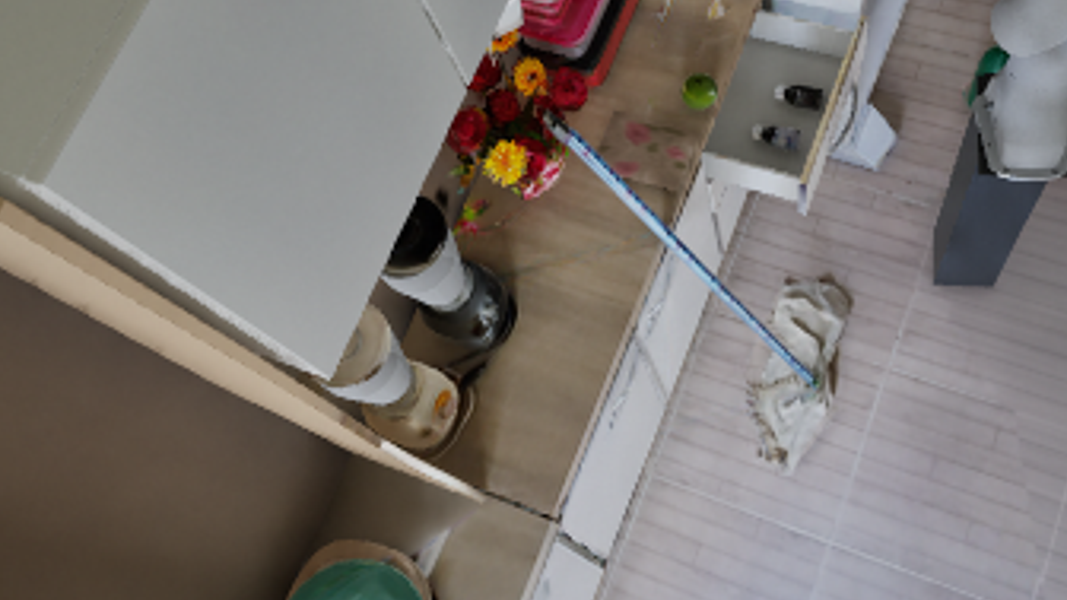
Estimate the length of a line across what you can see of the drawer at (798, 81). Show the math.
Actual size ≈ 38.0 cm
Endpoints: (757, 189), (822, 22)
Size in pixels = √((822 - 757)² + (189 - 22)²) = 179 px
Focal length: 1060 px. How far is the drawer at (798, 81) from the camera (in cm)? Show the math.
Depth = focal length · actual size / size in pixels = 1060 · 38.0 / 179 = 225.0 cm
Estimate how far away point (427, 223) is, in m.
1.649
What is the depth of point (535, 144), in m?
1.872
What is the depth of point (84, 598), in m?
1.328
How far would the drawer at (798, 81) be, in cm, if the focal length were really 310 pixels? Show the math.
Depth = focal length · actual size / size in pixels = 310 · 38.0 / 179 = 65.8 cm
